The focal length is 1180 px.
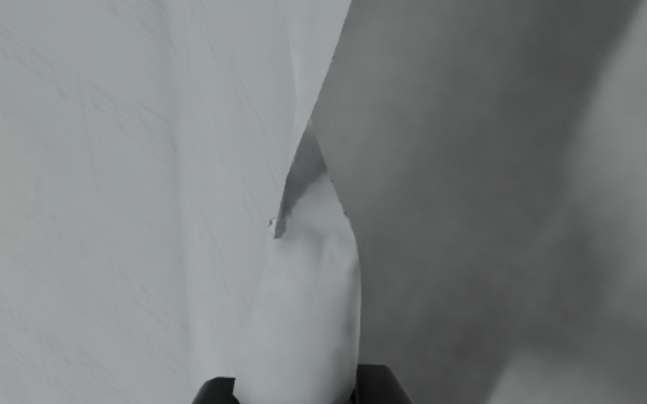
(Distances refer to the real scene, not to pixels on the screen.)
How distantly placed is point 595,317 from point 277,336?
0.053 m

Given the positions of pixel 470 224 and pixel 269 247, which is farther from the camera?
pixel 470 224

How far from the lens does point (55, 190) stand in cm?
19.5

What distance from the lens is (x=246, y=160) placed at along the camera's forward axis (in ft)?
0.392

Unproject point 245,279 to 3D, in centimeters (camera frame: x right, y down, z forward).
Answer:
(-0.9, 0.9, 14.0)

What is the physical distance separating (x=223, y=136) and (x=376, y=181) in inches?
0.83

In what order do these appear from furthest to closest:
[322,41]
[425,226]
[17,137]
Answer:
[17,137]
[425,226]
[322,41]

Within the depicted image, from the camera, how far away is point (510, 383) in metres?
0.149

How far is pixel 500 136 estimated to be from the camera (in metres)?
0.121

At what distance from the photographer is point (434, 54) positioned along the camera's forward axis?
0.393 ft

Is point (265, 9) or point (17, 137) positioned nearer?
point (265, 9)

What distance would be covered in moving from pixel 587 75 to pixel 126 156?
0.259 feet

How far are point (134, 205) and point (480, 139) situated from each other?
70 mm

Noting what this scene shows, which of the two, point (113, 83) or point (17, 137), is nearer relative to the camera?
point (113, 83)

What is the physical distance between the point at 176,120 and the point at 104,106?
18 millimetres

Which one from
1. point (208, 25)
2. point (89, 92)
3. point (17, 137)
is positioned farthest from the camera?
point (17, 137)

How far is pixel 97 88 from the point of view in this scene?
16.1 cm

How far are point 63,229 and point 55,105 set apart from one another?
0.116 feet

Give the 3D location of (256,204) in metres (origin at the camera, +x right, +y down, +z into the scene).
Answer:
(-0.007, 0.000, 0.122)

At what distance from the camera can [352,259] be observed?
0.091 meters

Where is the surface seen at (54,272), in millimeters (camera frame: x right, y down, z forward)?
(-50, 13, 217)

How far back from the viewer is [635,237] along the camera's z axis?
0.390 feet

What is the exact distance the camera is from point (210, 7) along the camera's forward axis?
0.112m
